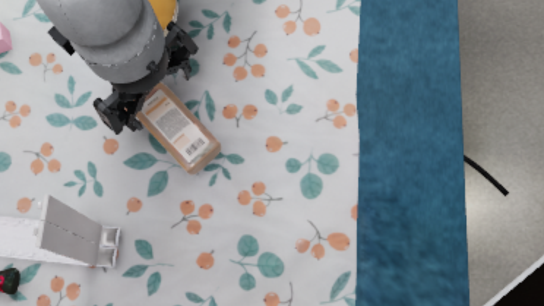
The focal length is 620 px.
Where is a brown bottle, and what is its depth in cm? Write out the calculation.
Position in the image: (167, 123)
Opposite edges: (161, 144), (193, 114)
Span in the image = √((193 - 161)² + (144 - 114)²) = 44 px
Real span ≈ 6.2 cm
Depth = focal length · real span / span in the image = 620 · 6.2 / 44 = 87.4 cm
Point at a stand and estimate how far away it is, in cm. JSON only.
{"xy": [46, 242], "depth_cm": 68.5}
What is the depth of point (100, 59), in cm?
60.1
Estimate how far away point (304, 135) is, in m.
0.903
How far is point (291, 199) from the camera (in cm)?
88.6
